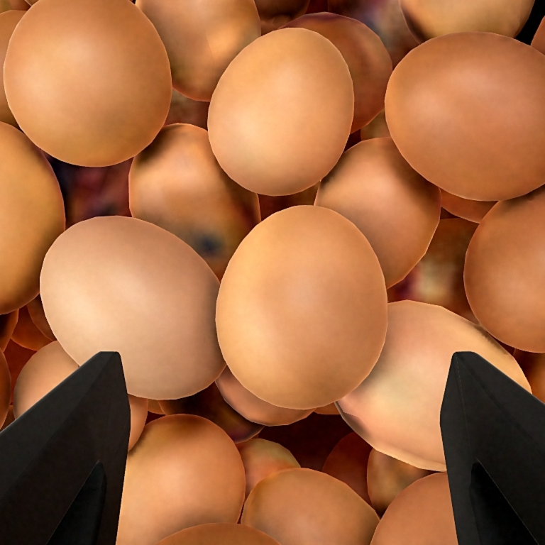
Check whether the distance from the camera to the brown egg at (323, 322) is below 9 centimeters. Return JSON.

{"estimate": false}

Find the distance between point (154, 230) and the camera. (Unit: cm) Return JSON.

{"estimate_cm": 16.0}

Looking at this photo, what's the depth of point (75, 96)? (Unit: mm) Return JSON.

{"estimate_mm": 151}

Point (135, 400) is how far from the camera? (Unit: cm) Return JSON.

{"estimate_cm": 17.5}

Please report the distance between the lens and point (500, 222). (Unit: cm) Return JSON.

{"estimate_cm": 15.7}

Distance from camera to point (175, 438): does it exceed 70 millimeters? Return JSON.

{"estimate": true}

